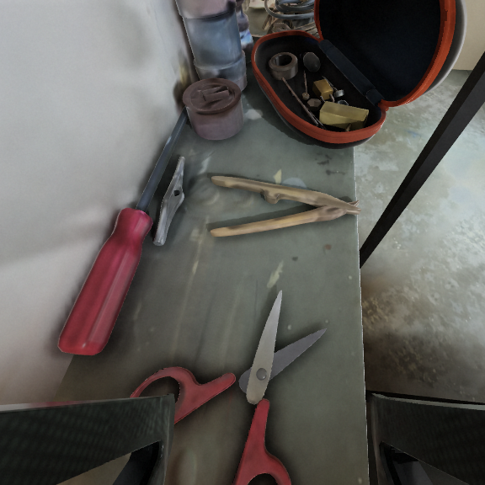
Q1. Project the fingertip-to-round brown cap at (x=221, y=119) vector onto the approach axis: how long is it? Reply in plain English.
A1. I'd say 0.139 meters.

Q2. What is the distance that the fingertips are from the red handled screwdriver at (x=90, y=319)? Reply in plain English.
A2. Around 0.131 meters to the red handled screwdriver at (x=90, y=319).

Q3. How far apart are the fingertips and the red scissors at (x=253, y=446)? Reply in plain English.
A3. I estimate 0.086 meters.

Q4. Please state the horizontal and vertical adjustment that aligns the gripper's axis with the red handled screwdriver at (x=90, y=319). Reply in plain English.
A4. The sideways and vertical offset from the gripper's axis to the red handled screwdriver at (x=90, y=319) is 0.105 meters left and 0.014 meters up.

